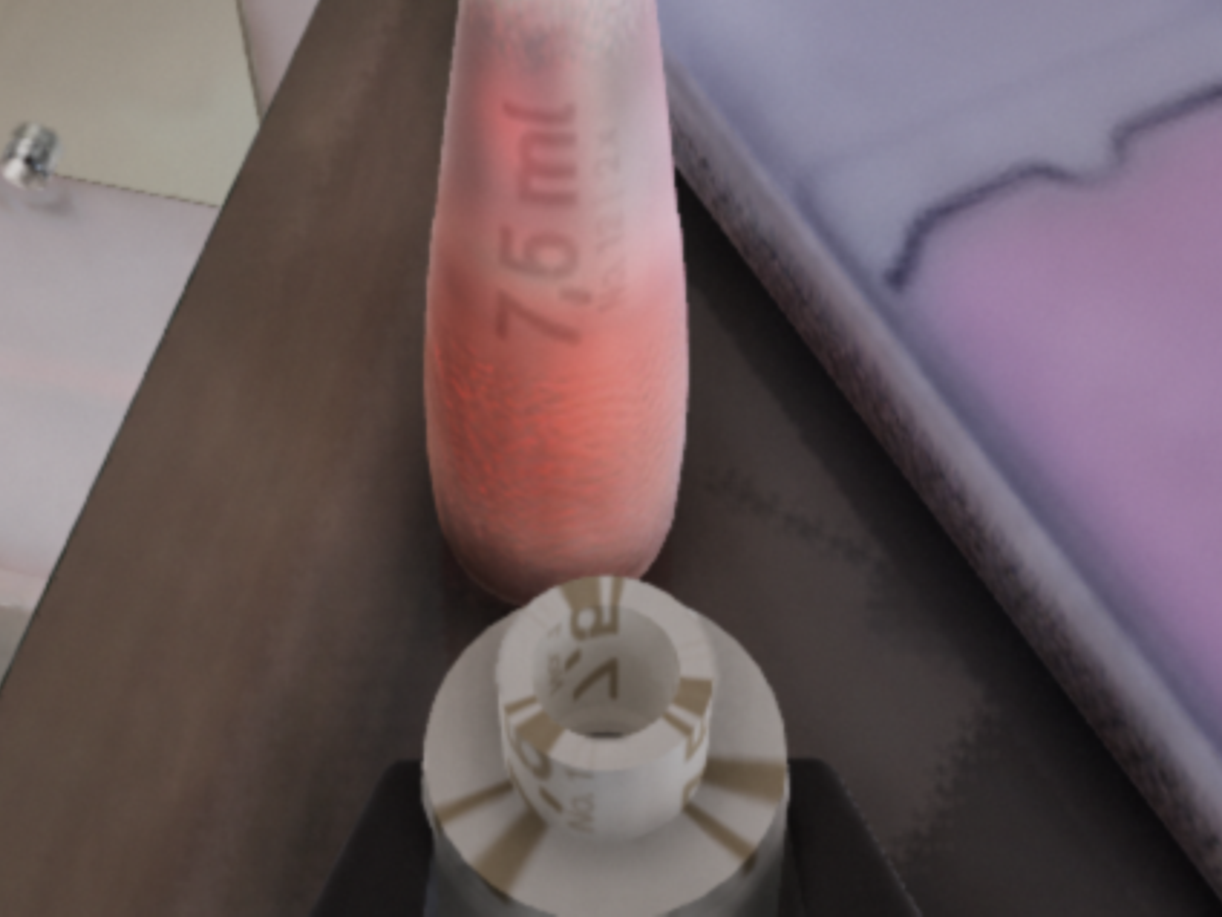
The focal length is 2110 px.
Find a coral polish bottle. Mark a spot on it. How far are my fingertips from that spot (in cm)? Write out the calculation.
Where the fingertips would meet: pixel (607, 821), depth ≈ 12.8 cm
Coral polish bottle: pixel (543, 209), depth ≈ 14.8 cm
Ahead = object depth − fingertip depth = 14.8 − 12.8 = 2.0 cm
Right of the fingertips ≈ -0.4 cm
Down from the fingertips ≈ -3.9 cm
Total distance = √(ahead² + right² + down²) = √(2.0² + (-0.4)² + (-3.9)²) = 4.4 cm
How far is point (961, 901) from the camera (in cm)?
17.6
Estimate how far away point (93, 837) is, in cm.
17.9
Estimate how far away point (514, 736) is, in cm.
10.6
